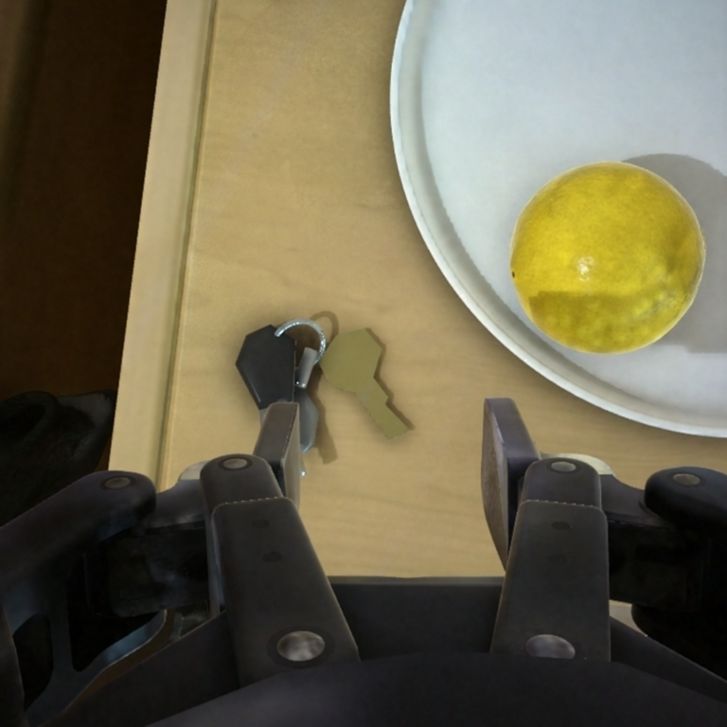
- From the wrist camera view, is the surface at <618, 423> on the gripper's left side? Answer yes or no.
- no
- Q: Based on the wrist camera image, which vertical direction must the end effector shift to point directly at the yellow lemon at <602, 264>?
- The answer is up.
- Tell me the distance from the camera to the yellow lemon at <602, 264>. Give it in centimetres.
- Somewhere near 26.4 centimetres.
- How far is the surface at <367, 568> from where the fingertips are, in centimetres?
- Around 14.6 centimetres, I'd say.
- What is the separation between the fingertips and the surface at <596, 199>, in centimetres?
- approx 13.2 centimetres
- By how much, and which way, is the yellow lemon at <602, 264> off to the side of the gripper, in centimetres?
- Something like 7.2 centimetres right.
